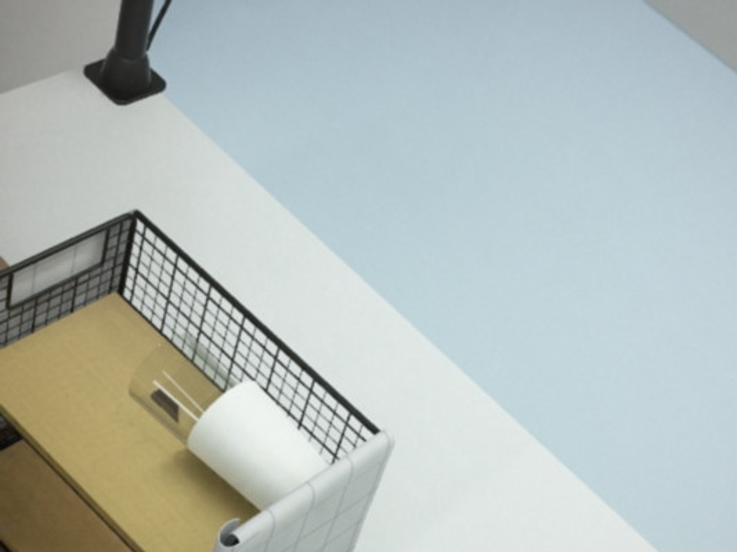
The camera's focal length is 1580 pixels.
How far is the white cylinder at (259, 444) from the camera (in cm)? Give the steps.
True size ~ 6.5 cm
Edges: (222, 477), (288, 419)
Size in pixels = sqrt((288 - 222)**2 + (477 - 419)**2) = 88 px
Depth = focal length * true size / size in pixels = 1580 * 6.5 / 88 = 116.7 cm
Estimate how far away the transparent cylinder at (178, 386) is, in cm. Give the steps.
True size ~ 6.3 cm
Edges: (153, 416), (208, 354)
Size in pixels = sqrt((208 - 153)**2 + (416 - 354)**2) = 83 px
Depth = focal length * true size / size in pixels = 1580 * 6.3 / 83 = 119.9 cm
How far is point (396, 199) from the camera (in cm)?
291.4
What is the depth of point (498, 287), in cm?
282.1
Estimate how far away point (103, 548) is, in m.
1.312
